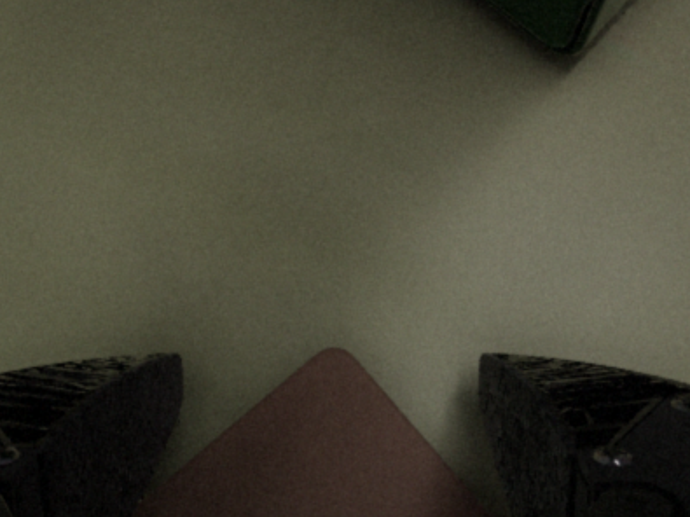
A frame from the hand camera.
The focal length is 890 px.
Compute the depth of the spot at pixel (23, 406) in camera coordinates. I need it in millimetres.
It's roughly 130mm from the lens.
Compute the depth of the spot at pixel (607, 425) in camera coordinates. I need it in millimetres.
It's roughly 120mm from the lens.
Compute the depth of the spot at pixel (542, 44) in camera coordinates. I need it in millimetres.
It's roughly 214mm from the lens.
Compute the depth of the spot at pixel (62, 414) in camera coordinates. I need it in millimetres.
It's roughly 128mm from the lens.
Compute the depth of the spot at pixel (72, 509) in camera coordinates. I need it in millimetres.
It's roughly 122mm from the lens.
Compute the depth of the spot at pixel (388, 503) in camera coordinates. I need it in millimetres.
It's roughly 187mm from the lens.
